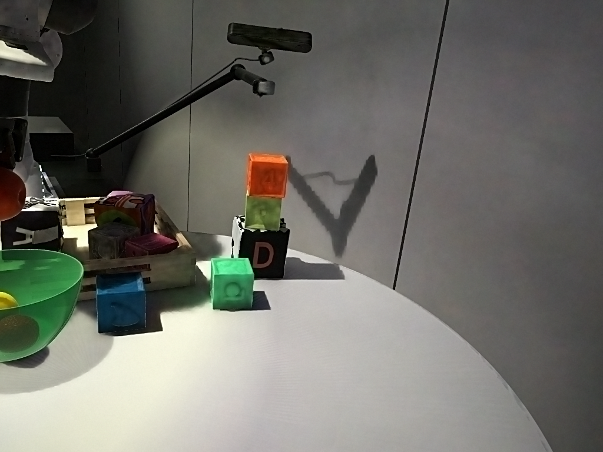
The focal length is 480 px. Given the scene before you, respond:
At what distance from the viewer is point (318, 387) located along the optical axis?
0.515 metres

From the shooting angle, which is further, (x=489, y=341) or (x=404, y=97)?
(x=404, y=97)

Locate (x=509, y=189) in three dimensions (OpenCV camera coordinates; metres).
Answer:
(0.395, -0.070, 0.902)

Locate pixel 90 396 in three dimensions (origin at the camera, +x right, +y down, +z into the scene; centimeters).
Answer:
(-20.8, 16.8, 46.9)

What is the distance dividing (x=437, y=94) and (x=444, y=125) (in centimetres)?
6.9

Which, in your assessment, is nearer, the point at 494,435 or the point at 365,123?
the point at 494,435

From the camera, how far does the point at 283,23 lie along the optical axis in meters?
1.524

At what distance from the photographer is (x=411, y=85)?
1.085 m

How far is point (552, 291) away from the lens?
0.850 meters

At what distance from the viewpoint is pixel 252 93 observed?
175.2 cm

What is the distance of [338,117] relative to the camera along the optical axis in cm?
132.9

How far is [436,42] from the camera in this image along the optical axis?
101.4 cm

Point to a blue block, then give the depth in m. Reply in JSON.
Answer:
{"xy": [129, 289], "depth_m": 0.574}

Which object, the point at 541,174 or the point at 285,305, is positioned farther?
the point at 541,174

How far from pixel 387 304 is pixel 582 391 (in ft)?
1.345

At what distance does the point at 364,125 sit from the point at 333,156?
162 mm

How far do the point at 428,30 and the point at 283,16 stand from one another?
25.25 inches

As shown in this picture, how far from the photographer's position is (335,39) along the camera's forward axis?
1.306 m

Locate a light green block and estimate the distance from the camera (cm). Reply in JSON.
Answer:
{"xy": [258, 214], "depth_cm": 72.3}
